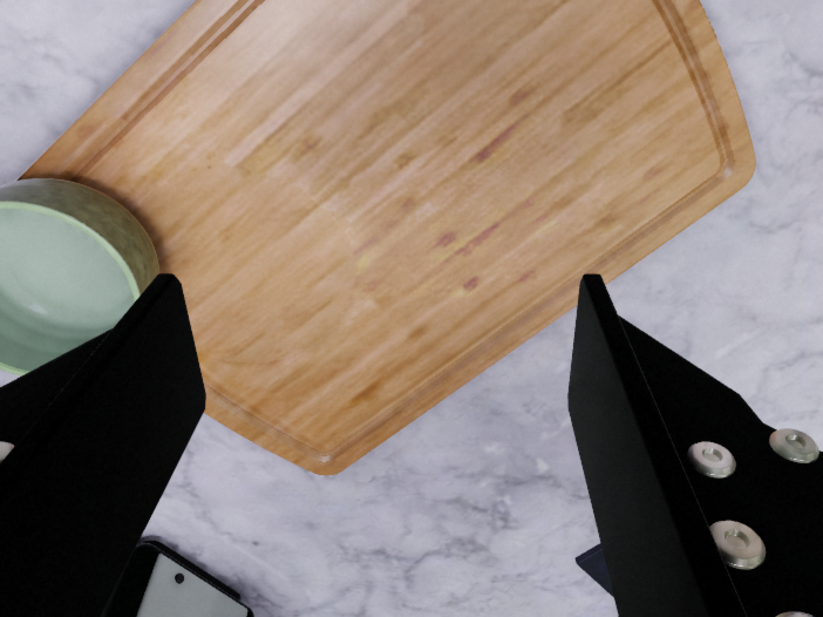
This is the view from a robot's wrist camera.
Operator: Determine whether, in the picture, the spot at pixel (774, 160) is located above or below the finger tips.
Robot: above
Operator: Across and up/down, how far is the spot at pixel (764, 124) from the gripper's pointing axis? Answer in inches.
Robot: right 8.5 in, down 2.5 in
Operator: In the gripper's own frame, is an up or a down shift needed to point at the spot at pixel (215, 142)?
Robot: down
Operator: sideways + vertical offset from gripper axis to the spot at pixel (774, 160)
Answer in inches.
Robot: right 9.0 in, down 3.4 in
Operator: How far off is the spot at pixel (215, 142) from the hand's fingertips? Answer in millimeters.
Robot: 331 mm
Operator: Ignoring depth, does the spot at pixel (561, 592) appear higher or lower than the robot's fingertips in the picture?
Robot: lower
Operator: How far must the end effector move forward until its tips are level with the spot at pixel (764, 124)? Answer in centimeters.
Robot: 34.3 cm
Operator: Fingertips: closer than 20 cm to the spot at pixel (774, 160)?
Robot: no
